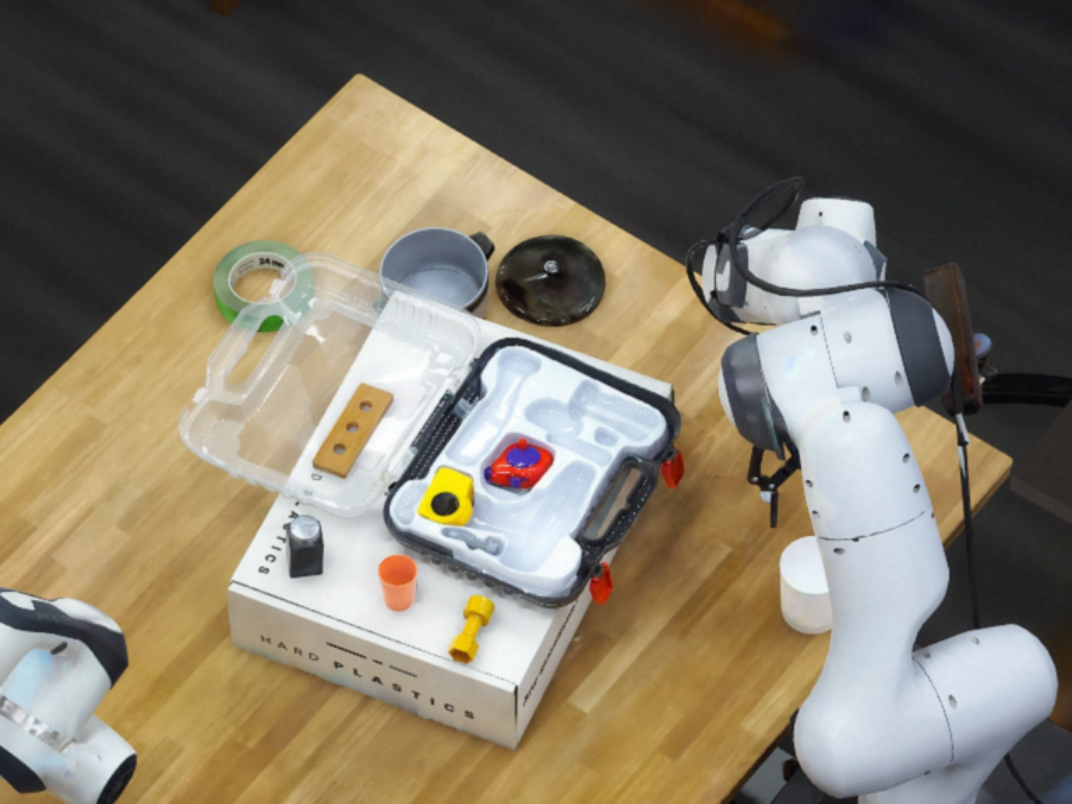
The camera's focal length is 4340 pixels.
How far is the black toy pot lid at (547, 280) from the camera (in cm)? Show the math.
Real size ≈ 12.2 cm
Edges: (495, 280), (605, 280)
Size in pixels = 605 − 495 = 110 px
Depth = focal length × real size ÷ size in pixels = 4340 × 12.2 ÷ 110 = 481.3 cm
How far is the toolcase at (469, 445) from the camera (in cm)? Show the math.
Real size ≈ 49.9 cm
Edges: (222, 338), (637, 518)
Size in pixels = √((637 − 222)² + (518 − 338)²) = 452 px
Depth = focal length × real size ÷ size in pixels = 4340 × 49.9 ÷ 452 = 479.1 cm
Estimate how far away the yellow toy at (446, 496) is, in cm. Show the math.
Real size ≈ 5.2 cm
Edges: (427, 488), (471, 508)
Size in pixels = √((471 − 427)² + (508 − 488)²) = 48 px
Depth = focal length × real size ÷ size in pixels = 4340 × 5.2 ÷ 48 = 470.2 cm
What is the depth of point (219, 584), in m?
4.601
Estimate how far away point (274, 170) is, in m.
4.935
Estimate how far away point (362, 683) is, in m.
4.503
